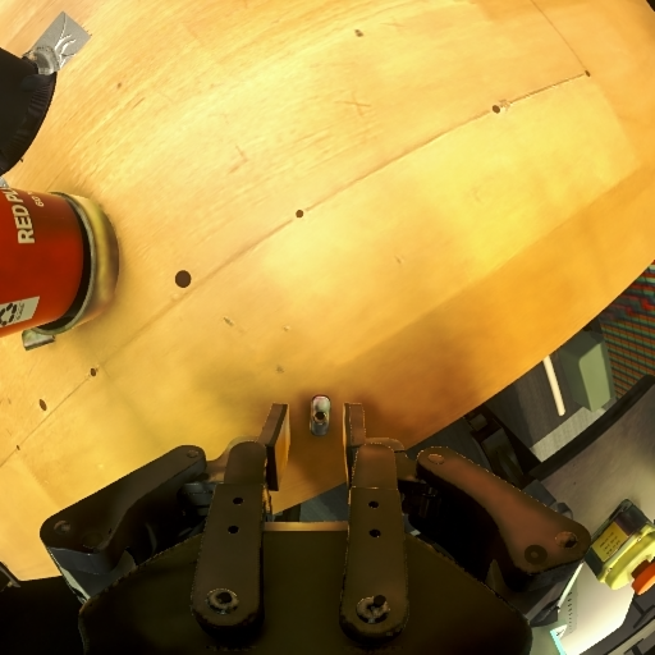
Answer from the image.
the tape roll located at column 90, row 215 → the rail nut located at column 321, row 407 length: 0.161 metres
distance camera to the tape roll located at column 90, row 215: 0.135 metres
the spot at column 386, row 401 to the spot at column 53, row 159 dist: 0.258 metres
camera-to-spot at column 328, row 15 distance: 0.129 metres
